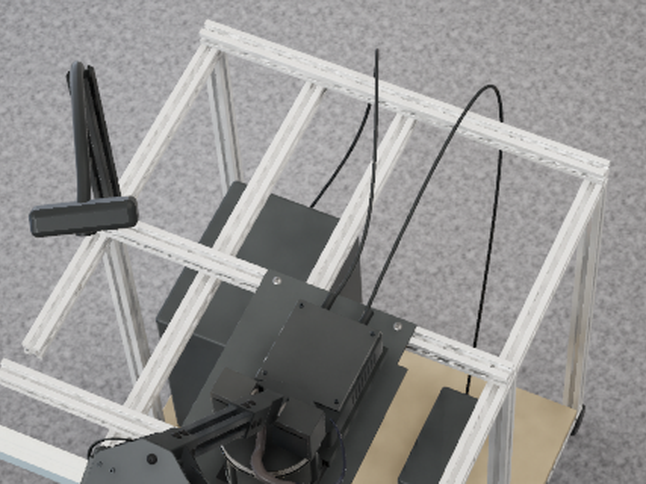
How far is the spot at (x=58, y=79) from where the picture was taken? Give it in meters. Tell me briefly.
It's 3.20 m away.

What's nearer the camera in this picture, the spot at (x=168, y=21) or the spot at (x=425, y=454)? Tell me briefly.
The spot at (x=425, y=454) is closer to the camera.

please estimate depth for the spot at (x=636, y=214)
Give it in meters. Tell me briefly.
Its depth is about 3.05 m.

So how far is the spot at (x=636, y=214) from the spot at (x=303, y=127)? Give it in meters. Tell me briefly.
Looks like 0.74 m.

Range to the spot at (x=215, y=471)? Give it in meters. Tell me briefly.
Looks like 2.20 m.

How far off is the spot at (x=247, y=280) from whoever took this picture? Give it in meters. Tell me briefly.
Roughly 2.32 m.

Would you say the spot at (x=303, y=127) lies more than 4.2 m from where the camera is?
no

